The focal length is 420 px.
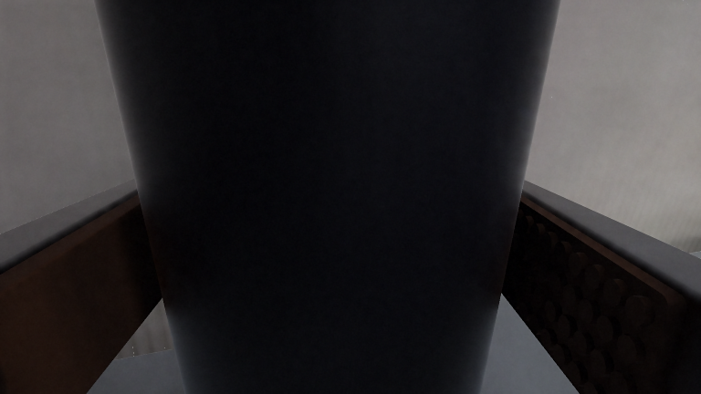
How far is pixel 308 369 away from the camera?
0.181ft

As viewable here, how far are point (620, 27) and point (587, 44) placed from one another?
0.66 inches

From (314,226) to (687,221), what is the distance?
0.292 m

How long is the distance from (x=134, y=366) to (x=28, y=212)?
0.210 feet

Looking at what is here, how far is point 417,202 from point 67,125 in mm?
132

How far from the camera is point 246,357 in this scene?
5.7 cm

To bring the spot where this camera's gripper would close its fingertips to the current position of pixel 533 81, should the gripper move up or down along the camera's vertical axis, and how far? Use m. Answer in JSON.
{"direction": "up", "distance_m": 0.017}

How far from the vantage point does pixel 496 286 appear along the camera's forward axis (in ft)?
0.214

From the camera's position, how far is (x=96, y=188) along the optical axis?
143 millimetres

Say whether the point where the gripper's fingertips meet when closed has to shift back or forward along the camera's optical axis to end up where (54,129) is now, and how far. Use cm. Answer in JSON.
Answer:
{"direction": "forward", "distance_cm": 3.0}

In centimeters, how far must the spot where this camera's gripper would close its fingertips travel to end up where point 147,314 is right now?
4.6

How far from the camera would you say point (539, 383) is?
0.490 ft

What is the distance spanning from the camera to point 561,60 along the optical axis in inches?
6.97

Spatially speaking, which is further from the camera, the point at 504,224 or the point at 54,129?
the point at 54,129

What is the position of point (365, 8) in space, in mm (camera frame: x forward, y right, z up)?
(37, 1, 16)

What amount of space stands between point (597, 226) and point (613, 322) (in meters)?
0.016

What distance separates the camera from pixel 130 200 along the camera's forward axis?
0.073 m

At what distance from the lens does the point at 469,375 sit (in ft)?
0.225

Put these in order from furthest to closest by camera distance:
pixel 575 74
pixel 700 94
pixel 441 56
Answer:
pixel 700 94
pixel 575 74
pixel 441 56

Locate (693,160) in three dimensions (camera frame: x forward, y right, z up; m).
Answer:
(0.229, 0.187, 0.020)

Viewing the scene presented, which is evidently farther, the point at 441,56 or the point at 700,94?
the point at 700,94

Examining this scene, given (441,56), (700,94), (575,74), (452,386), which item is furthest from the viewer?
(700,94)

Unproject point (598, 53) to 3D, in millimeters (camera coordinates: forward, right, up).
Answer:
(181, 107, 62)

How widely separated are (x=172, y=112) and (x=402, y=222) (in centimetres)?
2.7

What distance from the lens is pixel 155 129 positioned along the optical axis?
0.047 meters

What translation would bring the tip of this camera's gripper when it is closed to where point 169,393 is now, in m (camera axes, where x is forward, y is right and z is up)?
(0.038, -0.057, -0.062)

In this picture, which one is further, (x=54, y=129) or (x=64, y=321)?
(x=54, y=129)
